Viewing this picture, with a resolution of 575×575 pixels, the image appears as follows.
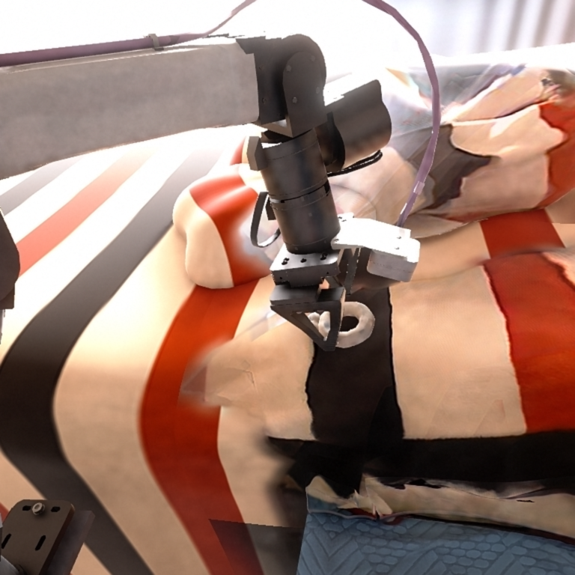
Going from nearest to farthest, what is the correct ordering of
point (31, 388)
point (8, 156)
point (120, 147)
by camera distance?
1. point (8, 156)
2. point (31, 388)
3. point (120, 147)

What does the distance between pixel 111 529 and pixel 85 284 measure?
1.193 ft

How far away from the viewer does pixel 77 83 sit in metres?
0.257

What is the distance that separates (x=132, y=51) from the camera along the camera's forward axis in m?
0.281

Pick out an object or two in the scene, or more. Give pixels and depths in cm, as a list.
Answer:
- cream ring (352, 306): 49.6 cm

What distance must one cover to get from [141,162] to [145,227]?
1.173 ft

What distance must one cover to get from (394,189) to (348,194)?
6.9cm

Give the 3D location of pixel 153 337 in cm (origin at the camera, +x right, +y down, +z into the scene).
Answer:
(-16.4, 6.1, 54.4)

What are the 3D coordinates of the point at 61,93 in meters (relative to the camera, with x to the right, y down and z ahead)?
(-0.129, -0.111, 0.254)

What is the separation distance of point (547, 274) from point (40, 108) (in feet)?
1.703

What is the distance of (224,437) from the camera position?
472 millimetres

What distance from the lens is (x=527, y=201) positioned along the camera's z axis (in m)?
0.635

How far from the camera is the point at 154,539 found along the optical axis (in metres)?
0.651

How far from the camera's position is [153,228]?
774 millimetres

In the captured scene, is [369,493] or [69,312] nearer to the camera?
[369,493]

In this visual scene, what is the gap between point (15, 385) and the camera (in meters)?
0.529

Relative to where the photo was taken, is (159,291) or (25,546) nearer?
(25,546)

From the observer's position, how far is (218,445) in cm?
47.3
